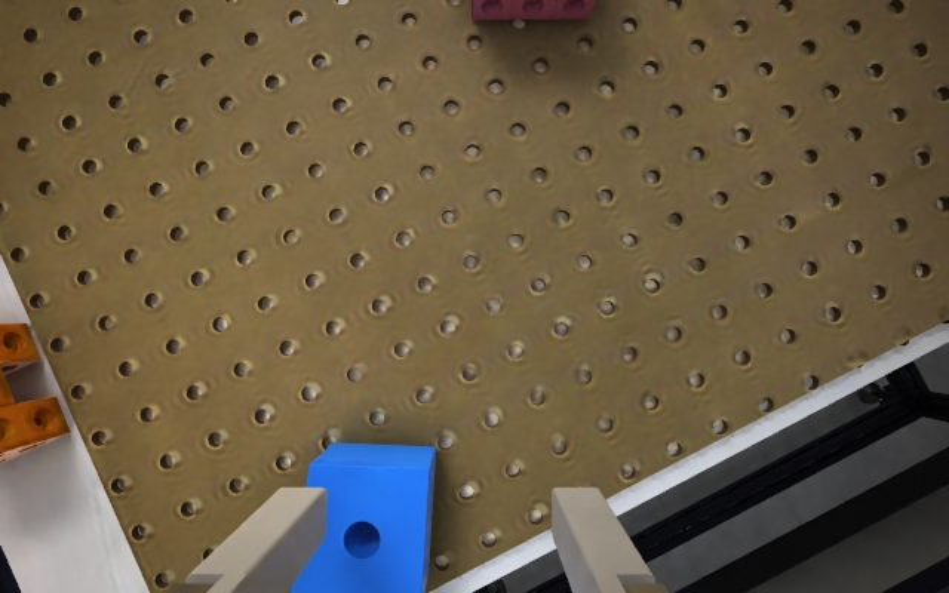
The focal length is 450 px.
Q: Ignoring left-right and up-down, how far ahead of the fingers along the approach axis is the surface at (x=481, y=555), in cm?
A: About 6.7cm
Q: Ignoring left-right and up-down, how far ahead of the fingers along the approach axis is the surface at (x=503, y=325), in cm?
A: About 6.5cm
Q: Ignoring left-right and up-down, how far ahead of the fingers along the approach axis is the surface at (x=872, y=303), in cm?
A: About 6.5cm
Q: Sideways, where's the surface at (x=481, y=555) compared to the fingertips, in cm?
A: 1.6cm right
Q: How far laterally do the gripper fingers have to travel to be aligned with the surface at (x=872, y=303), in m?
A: 0.211m right
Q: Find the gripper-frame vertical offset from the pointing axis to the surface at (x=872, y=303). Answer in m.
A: 0.076m up
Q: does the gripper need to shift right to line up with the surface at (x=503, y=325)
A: Yep
